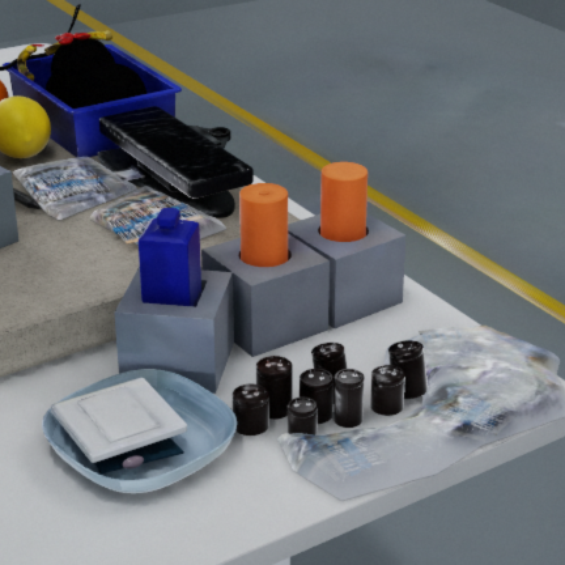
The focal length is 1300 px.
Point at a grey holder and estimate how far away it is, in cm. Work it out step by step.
Position in the image: (266, 325)
Endpoints: (232, 301), (329, 266)
Span in pixels = √((329 − 232)² + (301 − 266)²) = 103 px
Actual span ≈ 9.7 cm
Distance from the camera = focal length × actual span ÷ span in pixels = 1300 × 9.7 ÷ 103 = 122.4 cm
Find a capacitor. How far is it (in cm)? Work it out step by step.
Position in the image: (255, 408)
Endpoints: (250, 383), (250, 435)
Span in pixels = 435 − 383 = 52 px
Actual span ≈ 4.5 cm
Distance from the camera = focal length × actual span ÷ span in pixels = 1300 × 4.5 ÷ 52 = 112.5 cm
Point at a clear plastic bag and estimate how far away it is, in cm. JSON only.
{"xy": [484, 373], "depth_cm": 116.8}
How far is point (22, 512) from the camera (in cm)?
101.4
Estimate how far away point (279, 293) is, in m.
1.21
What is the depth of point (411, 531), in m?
2.08
